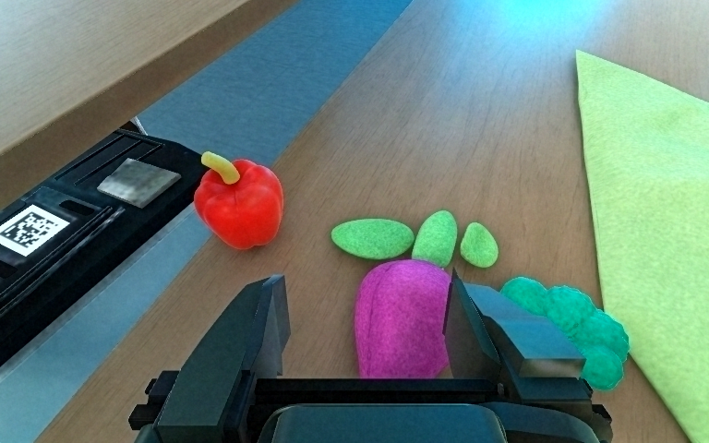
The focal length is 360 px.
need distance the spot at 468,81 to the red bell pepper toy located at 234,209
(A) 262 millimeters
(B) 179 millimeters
A
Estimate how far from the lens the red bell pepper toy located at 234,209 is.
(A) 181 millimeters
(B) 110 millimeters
A
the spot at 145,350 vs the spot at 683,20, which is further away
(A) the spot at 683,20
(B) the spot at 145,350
A
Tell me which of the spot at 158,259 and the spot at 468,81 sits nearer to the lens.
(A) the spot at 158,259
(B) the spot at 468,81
B
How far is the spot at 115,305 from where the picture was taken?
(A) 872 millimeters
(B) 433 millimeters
B
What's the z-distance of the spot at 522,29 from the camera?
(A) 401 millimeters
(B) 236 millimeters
A
